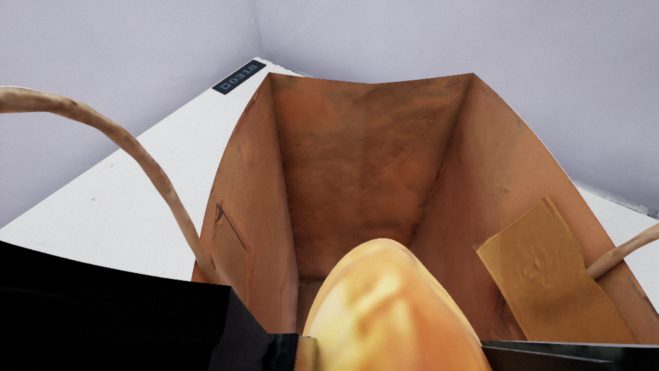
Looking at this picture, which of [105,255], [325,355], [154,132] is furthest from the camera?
[154,132]

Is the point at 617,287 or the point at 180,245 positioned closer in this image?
the point at 617,287

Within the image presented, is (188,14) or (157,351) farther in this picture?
(188,14)

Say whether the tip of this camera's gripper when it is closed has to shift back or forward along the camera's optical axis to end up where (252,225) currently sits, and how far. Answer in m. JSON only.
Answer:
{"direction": "forward", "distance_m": 0.109}

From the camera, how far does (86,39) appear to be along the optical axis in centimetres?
47.2

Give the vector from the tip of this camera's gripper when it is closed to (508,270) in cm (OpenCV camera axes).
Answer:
(7.3, 0.7, 8.8)

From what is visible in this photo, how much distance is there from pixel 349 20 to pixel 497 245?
51.7cm

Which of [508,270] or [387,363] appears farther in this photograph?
[508,270]

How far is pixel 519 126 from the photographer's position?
17.3 centimetres

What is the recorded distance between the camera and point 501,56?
0.493 m

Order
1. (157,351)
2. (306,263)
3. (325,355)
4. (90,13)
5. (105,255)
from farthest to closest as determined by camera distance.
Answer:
1. (90,13)
2. (105,255)
3. (306,263)
4. (325,355)
5. (157,351)

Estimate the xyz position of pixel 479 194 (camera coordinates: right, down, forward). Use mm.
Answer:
(88, 5, 211)

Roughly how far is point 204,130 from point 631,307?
54.7 centimetres

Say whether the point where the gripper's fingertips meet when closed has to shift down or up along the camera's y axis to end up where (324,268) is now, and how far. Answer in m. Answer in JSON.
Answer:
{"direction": "down", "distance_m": 0.055}

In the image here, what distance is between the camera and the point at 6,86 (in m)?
0.062

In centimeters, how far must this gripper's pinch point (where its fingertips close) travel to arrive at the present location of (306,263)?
29.3

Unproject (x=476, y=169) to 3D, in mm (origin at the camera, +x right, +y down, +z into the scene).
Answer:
(86, -10, 211)

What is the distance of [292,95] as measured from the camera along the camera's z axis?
20.3cm

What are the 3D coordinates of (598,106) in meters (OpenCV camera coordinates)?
(0.348, -0.102, 0.465)

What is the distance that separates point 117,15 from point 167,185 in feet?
1.679

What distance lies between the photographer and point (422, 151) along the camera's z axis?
9.47 inches

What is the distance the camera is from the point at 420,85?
0.194 metres

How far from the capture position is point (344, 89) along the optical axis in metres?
0.194

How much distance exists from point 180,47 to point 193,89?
0.080 meters

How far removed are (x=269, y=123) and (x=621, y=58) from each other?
1.451 ft

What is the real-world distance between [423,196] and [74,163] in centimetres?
51.7

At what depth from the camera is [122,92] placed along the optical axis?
0.545 metres
